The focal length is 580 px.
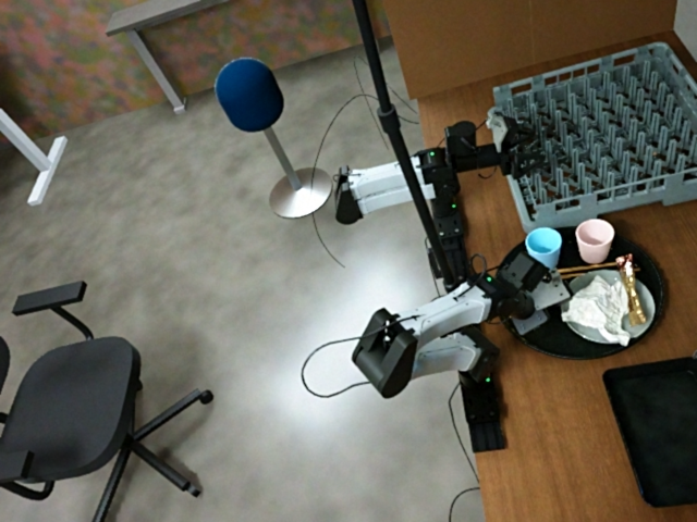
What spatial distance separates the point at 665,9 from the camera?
5.564 ft

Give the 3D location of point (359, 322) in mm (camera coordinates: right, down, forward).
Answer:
(47, 250, 2343)

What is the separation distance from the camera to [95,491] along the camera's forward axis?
2238mm

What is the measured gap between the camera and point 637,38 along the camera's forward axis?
177.0 centimetres

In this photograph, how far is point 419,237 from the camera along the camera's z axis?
2.52 m

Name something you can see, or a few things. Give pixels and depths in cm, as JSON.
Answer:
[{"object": "grey dishwasher rack", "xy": [502, 98], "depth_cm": 169.4}, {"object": "pink cup", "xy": [591, 243], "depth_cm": 136.2}, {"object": "white crumpled tissue", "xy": [608, 313], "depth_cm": 122.6}]

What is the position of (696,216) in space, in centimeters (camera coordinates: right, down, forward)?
(81.0, -10.3, 134.1)

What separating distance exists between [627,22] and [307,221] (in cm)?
157.3

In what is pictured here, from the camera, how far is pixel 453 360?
1078 millimetres

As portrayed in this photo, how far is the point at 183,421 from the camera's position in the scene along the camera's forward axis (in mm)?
2310

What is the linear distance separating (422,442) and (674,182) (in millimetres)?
1144

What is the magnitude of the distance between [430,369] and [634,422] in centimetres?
42.3

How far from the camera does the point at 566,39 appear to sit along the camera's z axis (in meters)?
1.77

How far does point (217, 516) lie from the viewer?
2.03 meters

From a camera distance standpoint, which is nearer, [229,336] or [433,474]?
[433,474]

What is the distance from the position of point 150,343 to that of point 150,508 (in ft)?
2.46

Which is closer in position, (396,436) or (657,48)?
(657,48)

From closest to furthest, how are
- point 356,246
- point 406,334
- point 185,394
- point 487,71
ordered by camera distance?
point 406,334, point 487,71, point 185,394, point 356,246
